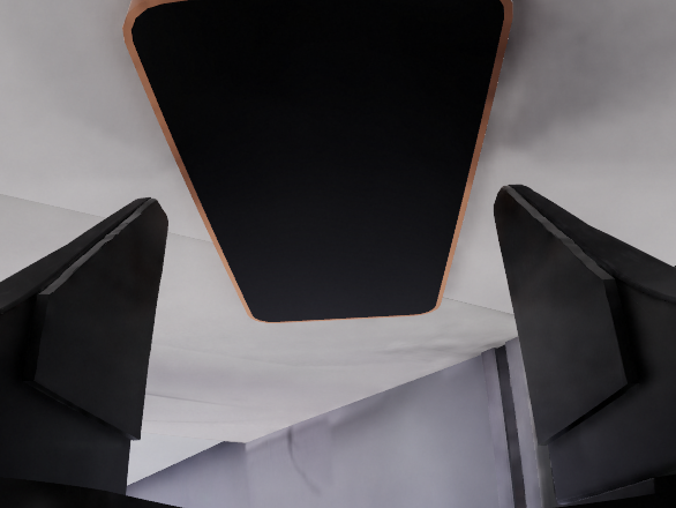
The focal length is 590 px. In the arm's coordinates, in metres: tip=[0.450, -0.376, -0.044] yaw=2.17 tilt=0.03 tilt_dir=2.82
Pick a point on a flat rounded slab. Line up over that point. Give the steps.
Flat rounded slab: pixel (253, 84)
Going straight down, the gripper lands at: (326, 163)
Offset right in the picture: about -0.013 m
Offset up in the picture: about 0.029 m
Picture right, in the arm's axes = (cos(yaw), sin(yaw)) = (cos(2.17), sin(2.17)) = (-0.564, 0.826)
Picture up, in the arm's axes = (-sin(yaw), cos(yaw)) = (-0.826, -0.564)
Move = offset right * picture right + offset up * picture up = -0.013 * (-0.564, 0.826) + 0.029 * (-0.826, -0.564) = (-0.017, -0.027) m
Goal = tip + move = (0.450, -0.376) + (-0.017, -0.027) = (0.433, -0.403) m
Length of the move = sqrt((-0.017)^2 + (-0.027)^2) = 0.032 m
Lined up before the move (within 0.02 m)? 0.032 >= 0.02, so no
